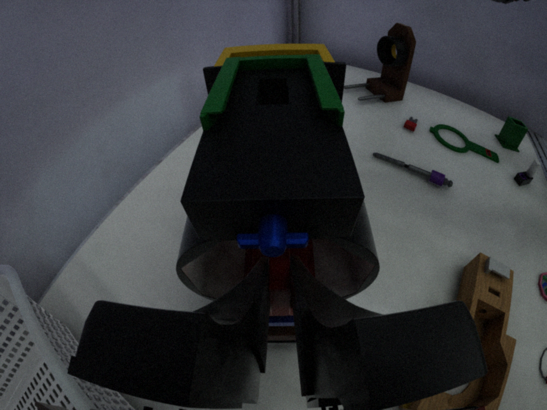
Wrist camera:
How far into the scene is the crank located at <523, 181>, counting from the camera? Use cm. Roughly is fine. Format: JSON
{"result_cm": 31}
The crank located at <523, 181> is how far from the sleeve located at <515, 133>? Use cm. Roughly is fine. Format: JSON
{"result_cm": 14}
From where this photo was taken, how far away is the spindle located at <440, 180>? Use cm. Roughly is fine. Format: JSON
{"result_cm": 32}
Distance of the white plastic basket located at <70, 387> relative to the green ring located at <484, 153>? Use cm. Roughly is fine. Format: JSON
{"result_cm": 64}
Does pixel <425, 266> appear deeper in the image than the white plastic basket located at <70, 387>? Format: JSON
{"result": true}
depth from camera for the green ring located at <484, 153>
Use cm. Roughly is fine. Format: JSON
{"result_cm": 37}
